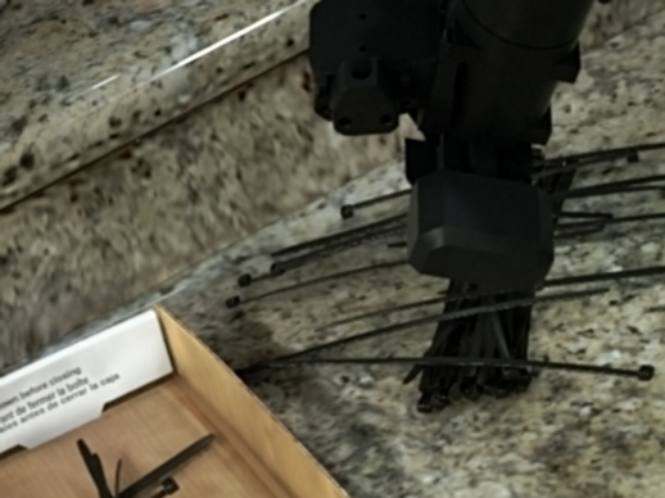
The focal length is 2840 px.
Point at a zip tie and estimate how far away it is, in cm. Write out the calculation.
Pixel: (274, 270)
Endpoints: (269, 272), (400, 224)
Apparent size = √((400 - 269)² + (272 - 224)²) = 140 px
Physical size ≈ 7.0 cm
Depth = focal length × physical size / apparent size = 2840 × 7.0 / 140 = 142.0 cm
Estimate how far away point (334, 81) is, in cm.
123.3
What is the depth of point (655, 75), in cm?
152.0
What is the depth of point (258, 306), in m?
1.431
